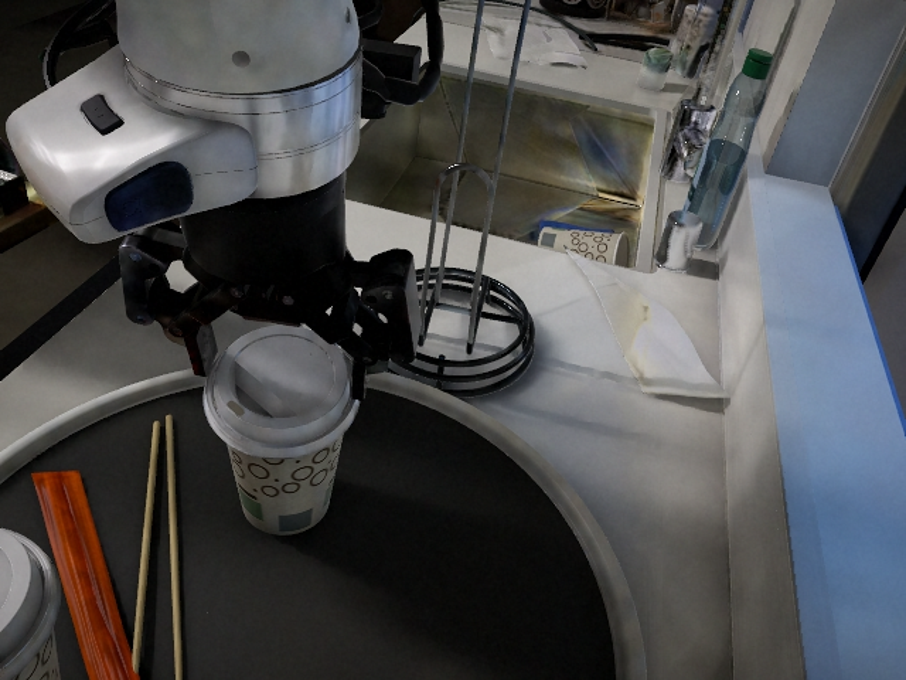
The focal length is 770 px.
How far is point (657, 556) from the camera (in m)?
0.564
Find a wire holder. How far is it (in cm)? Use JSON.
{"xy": [482, 298], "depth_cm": 72.4}
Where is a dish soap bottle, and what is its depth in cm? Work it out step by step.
Location: (724, 174)
Edges: (706, 142), (747, 156)
Size in the image = sqrt((747 - 706)^2 + (156 - 142)^2) = 43 px
Real size: about 4.7 cm
Distance = focal length * real size / size in the image = 770 * 4.7 / 43 = 84.2 cm
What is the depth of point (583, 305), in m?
0.810
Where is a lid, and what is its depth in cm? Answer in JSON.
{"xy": [282, 360], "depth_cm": 45.4}
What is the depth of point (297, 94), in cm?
26.6
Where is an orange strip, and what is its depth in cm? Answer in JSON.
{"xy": [88, 622], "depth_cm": 44.0}
